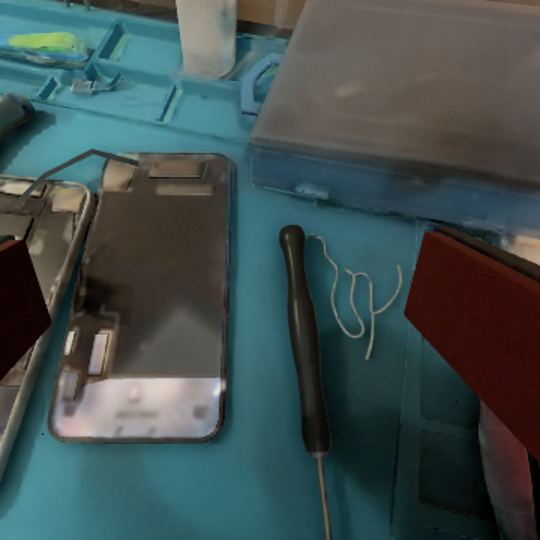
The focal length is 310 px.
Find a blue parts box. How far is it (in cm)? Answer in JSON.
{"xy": [399, 188], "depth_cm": 15.5}
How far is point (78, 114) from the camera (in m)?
0.200
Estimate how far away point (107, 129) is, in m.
0.196
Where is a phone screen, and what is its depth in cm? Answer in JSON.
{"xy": [168, 321], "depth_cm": 14.8}
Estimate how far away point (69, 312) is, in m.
0.153
